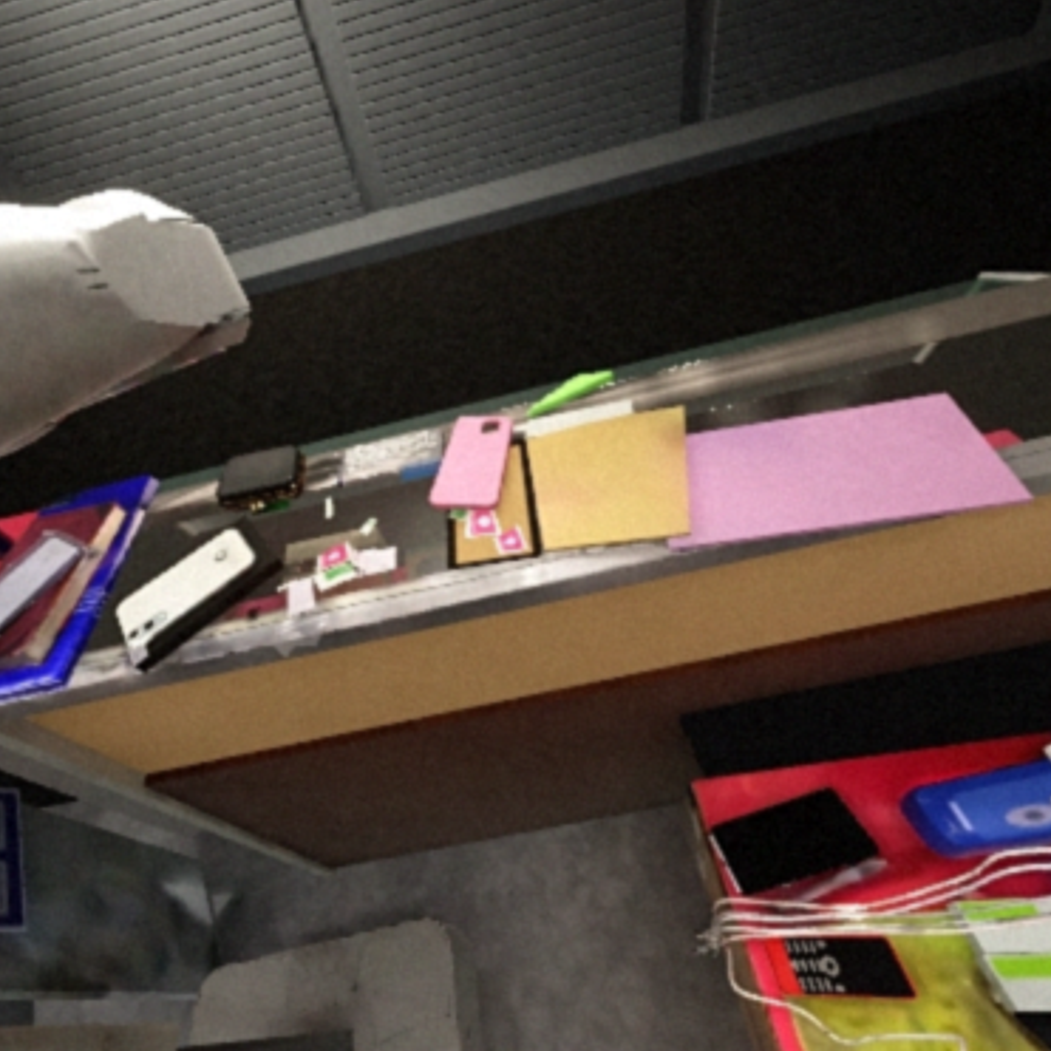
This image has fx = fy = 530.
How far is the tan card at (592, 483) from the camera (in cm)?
55.7
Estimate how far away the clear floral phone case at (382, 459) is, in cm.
68.9
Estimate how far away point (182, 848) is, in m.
1.427
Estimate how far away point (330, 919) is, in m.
1.250
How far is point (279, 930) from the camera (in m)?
1.256
